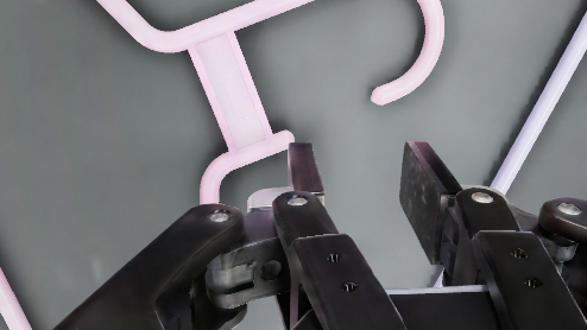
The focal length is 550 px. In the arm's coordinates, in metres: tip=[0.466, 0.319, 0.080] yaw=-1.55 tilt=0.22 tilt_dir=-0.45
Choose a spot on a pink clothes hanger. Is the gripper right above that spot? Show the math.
Pink clothes hanger: pixel (216, 36)
Spot straight below the gripper: (324, 141)
Error right in the picture ≈ -0.041 m
Error up in the picture ≈ 0.041 m
Picture right, in the arm's axes = (cos(yaw), sin(yaw)) = (cos(-1.55), sin(-1.55)) = (0.021, -1.000)
Picture up, in the arm's axes = (-sin(yaw), cos(yaw)) = (1.000, 0.021)
Move = error right * picture right + error up * picture up = -0.041 * (0.021, -1.000) + 0.041 * (1.000, 0.021) = (0.040, 0.042) m
Target = tip + move = (0.466, 0.319) + (0.040, 0.042) = (0.506, 0.361) m
Distance to move = sqrt(0.040^2 + 0.042^2) = 0.058 m
Lined up (within 0.02 m)? 0.058 >= 0.02, so no
